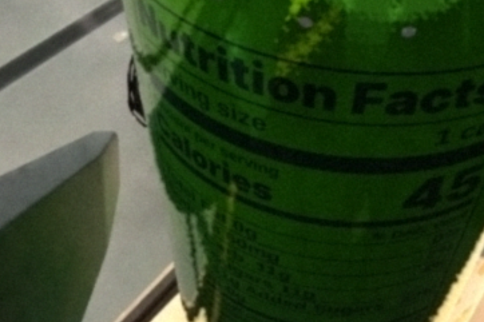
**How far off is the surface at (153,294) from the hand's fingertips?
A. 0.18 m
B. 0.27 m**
B. 0.27 m

